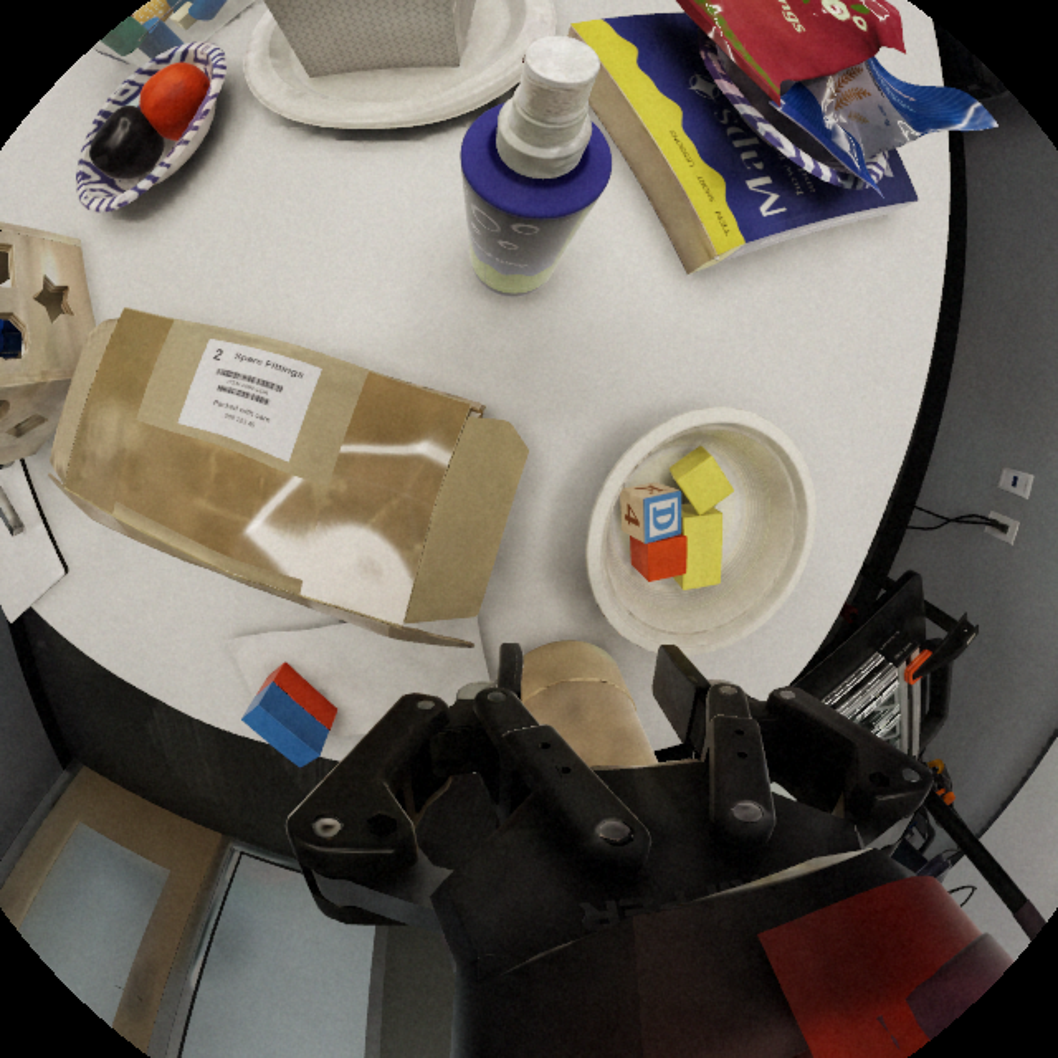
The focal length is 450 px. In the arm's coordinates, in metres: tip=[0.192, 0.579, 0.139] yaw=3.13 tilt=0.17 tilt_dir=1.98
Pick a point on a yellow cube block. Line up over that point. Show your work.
Yellow cube block: pixel (708, 486)
Spot straight below the gripper: (541, 537)
Error right in the image ≈ 0.094 m
Error up in the image ≈ 0.048 m
Image right, in the arm's axes = (cos(yaw), sin(yaw)) = (cos(3.13), sin(3.13)) = (-1.000, 0.012)
Image up, in the arm's axes = (-sin(yaw), cos(yaw)) = (-0.012, -1.000)
Move = error right × image right + error up × image up = 0.094 × (-1.000, 0.012) + 0.048 × (-0.012, -1.000) = (-0.095, -0.047) m
Goal = tip + move = (0.192, 0.579) + (-0.095, -0.047) = (0.097, 0.532) m
Length of the move = √((-0.095)² + (-0.047)²) = 0.106 m
Lined up already (within 0.02 m)? 0.106 ≥ 0.02, so no
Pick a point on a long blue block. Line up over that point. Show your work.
Long blue block: pixel (300, 729)
Spot straight below the gripper: (541, 537)
Error right in the image ≈ -0.172 m
Error up in the image ≈ -0.131 m
Image right, in the arm's axes = (cos(yaw), sin(yaw)) = (cos(3.13), sin(3.13)) = (-1.000, 0.012)
Image up, in the arm's axes = (-sin(yaw), cos(yaw)) = (-0.012, -1.000)
Move = error right × image right + error up × image up = -0.172 × (-1.000, 0.012) + (-0.131) × (-0.012, -1.000) = (0.174, 0.129) m
Goal = tip + move = (0.192, 0.579) + (0.174, 0.129) = (0.366, 0.708) m
Length of the move = √(0.174² + 0.129²) = 0.217 m
Lined up already (within 0.02 m)? 0.217 ≥ 0.02, so no
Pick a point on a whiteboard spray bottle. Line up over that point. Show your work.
Whiteboard spray bottle: pixel (508, 260)
Spot straight below the gripper: (541, 537)
Error right in the image ≈ -0.034 m
Error up in the image ≈ 0.156 m
Image right, in the arm's axes = (cos(yaw), sin(yaw)) = (cos(3.13), sin(3.13)) = (-1.000, 0.012)
Image up, in the arm's axes = (-sin(yaw), cos(yaw)) = (-0.012, -1.000)
Move = error right × image right + error up × image up = -0.034 × (-1.000, 0.012) + 0.156 × (-0.012, -1.000) = (0.032, -0.156) m
Goal = tip + move = (0.192, 0.579) + (0.032, -0.156) = (0.224, 0.423) m
Length of the move = √(0.032² + (-0.156)²) = 0.159 m
Lined up already (within 0.02 m)? 0.159 ≥ 0.02, so no
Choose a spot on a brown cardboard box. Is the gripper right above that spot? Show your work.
Brown cardboard box: pixel (223, 483)
Spot straight below the gripper: (541, 537)
Error right in the image ≈ -0.178 m
Error up in the image ≈ 0.052 m
Image right, in the arm's axes = (cos(yaw), sin(yaw)) = (cos(3.13), sin(3.13)) = (-1.000, 0.012)
Image up, in the arm's axes = (-sin(yaw), cos(yaw)) = (-0.012, -1.000)
Move = error right × image right + error up × image up = -0.178 × (-1.000, 0.012) + 0.052 × (-0.012, -1.000) = (0.177, -0.054) m
Goal = tip + move = (0.192, 0.579) + (0.177, -0.054) = (0.369, 0.525) m
Length of the move = √(0.177² + (-0.054)²) = 0.185 m
Lined up (within 0.02 m)? 0.185 ≥ 0.02, so no
